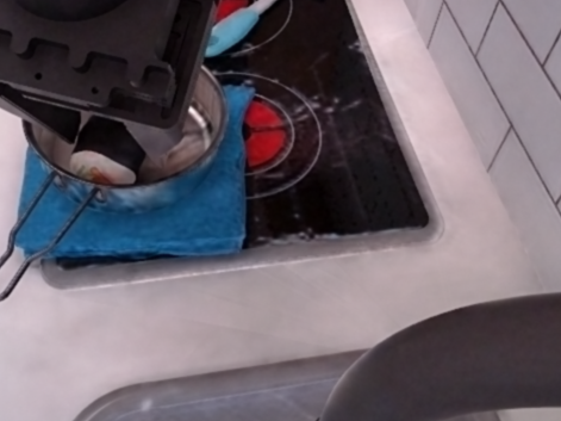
- How far is the spot at (x=114, y=24) away from the spot at (x=73, y=158)? (in millimetres)
- 107 millimetres.
- Distance of the spot at (x=114, y=24) from the lens? (in millimetres)
- 223 millimetres.
- The spot at (x=329, y=91) closer than the spot at (x=254, y=252)? True or false?
- False.
- is the camera less than 700 millimetres away from the spot at (x=400, y=239)
True or false?
- True.
- How far does the camera sit from the spot at (x=73, y=158)? (in millimetres)
- 315 millimetres.
